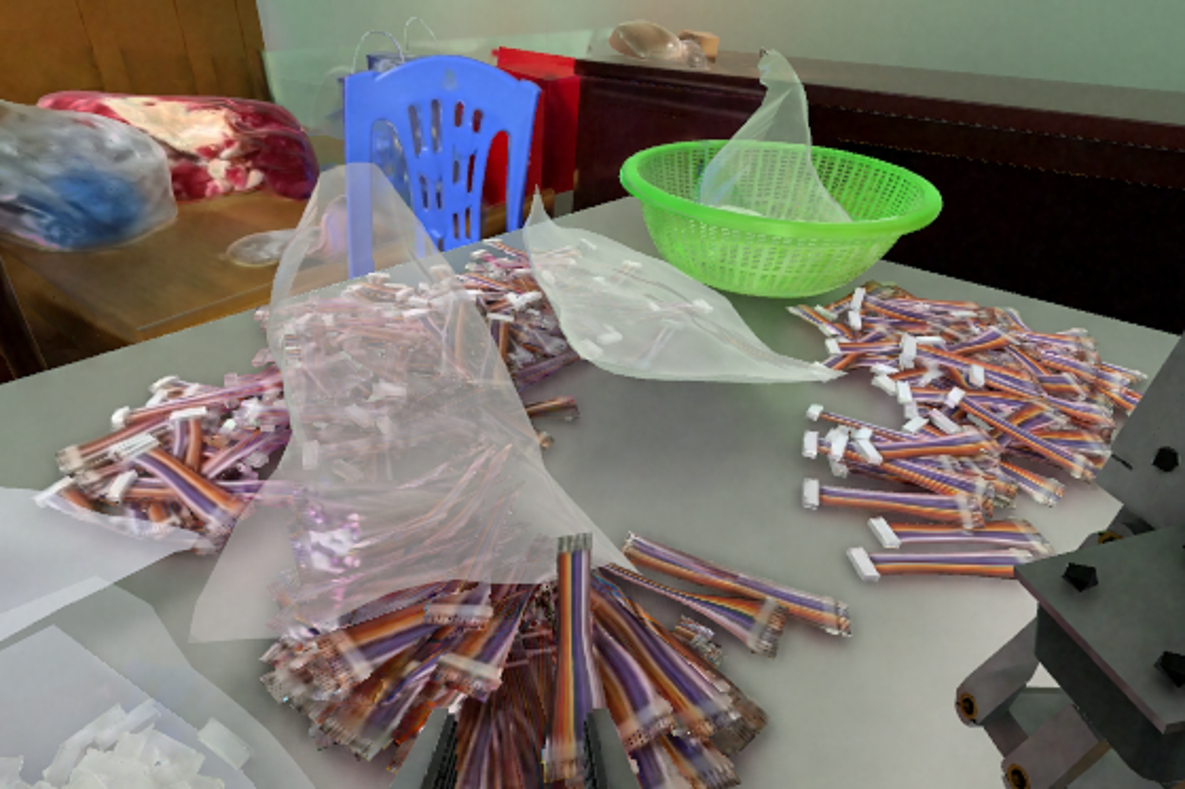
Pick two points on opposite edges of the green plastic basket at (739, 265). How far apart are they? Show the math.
Physical span: about 24.9 cm
Edges: (641, 211), (911, 230)
Apparent span = sqrt((911 - 641)^2 + (230 - 211)^2) = 271 px
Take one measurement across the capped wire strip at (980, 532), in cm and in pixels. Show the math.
Physical span: about 10.2 cm
Edges: (872, 529), (1040, 534)
Apparent span = sqrt((1040 - 872)^2 + (534 - 529)^2) = 168 px
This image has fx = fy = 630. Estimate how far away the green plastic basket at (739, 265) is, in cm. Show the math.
Distance from the camera = focal length * physical span / apparent span = 630 * 24.9 / 271 = 57.9 cm
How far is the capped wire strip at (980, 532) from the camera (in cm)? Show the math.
Distance from the camera = focal length * physical span / apparent span = 630 * 10.2 / 168 = 38.2 cm
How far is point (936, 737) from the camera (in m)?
0.271
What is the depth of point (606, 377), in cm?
51.0
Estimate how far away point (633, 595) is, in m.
0.329
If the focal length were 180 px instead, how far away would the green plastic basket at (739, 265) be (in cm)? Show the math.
Distance from the camera = focal length * physical span / apparent span = 180 * 24.9 / 271 = 16.5 cm
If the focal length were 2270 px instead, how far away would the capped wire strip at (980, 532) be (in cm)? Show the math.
Distance from the camera = focal length * physical span / apparent span = 2270 * 10.2 / 168 = 137.8 cm
